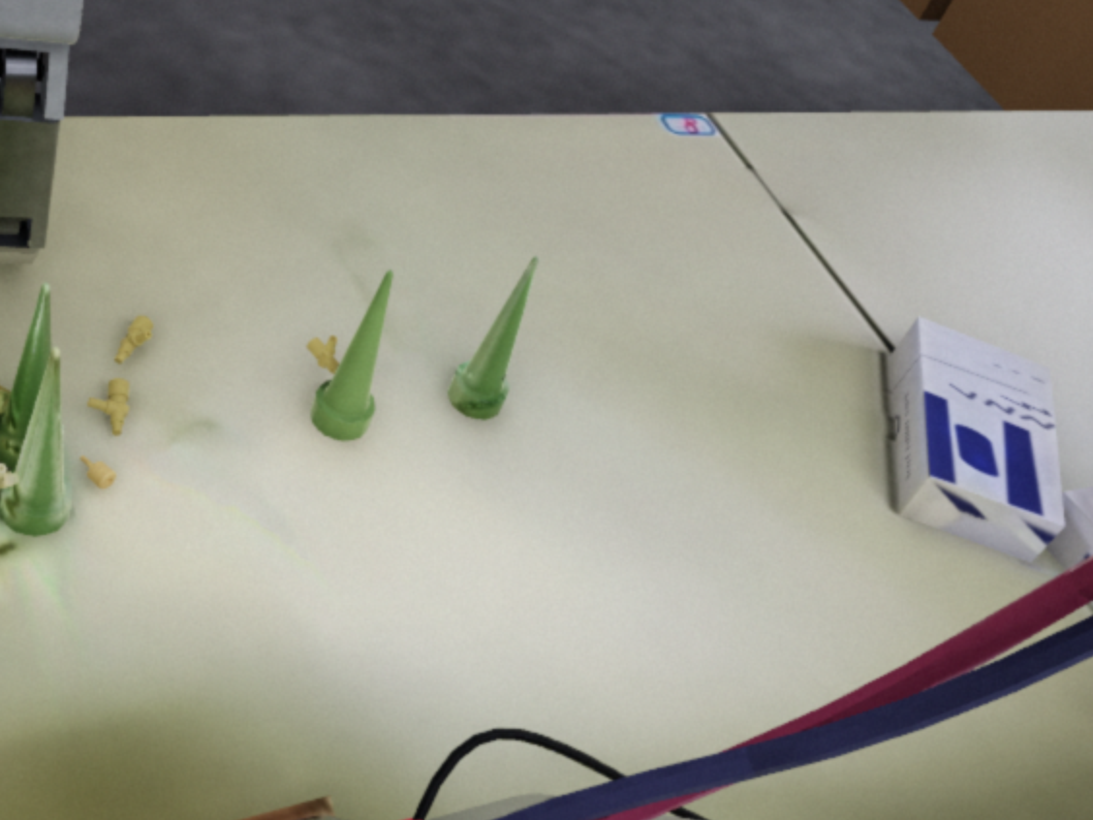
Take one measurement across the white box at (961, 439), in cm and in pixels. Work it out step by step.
Physical span ≈ 9.3 cm
Opposite edges: (895, 443), (1055, 435)
Span in pixels = √((1055 − 895)² + (443 − 435)²) = 160 px
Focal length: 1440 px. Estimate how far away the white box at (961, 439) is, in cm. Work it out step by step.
Depth = focal length × physical span / span in pixels = 1440 × 9.3 / 160 = 83.7 cm
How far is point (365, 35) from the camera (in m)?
2.36
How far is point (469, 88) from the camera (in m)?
2.34
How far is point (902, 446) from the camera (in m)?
0.82
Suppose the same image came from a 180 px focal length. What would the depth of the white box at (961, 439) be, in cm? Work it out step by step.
Depth = focal length × physical span / span in pixels = 180 × 9.3 / 160 = 10.5 cm
